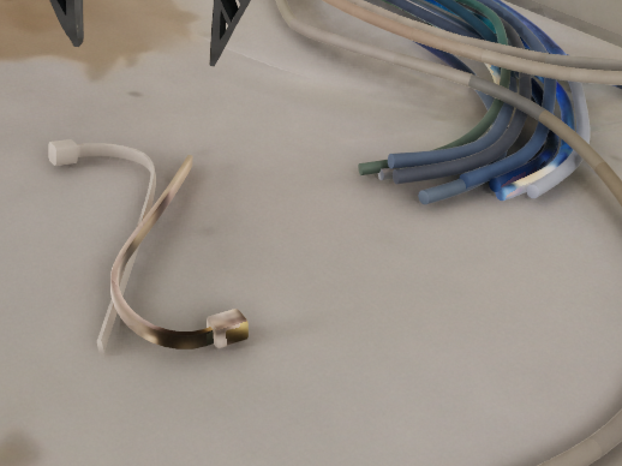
Depth comparison of the cable tie @ <231, 326> and point <471, 169>: the farther is point <471, 169>.
The distance from the camera to point <120, 306> is 0.264 m.
The depth of point <495, 39> is 0.467 m.
Comparing how far point <550, 178> and point <446, 25> are from the camera, the farther is point <446, 25>.
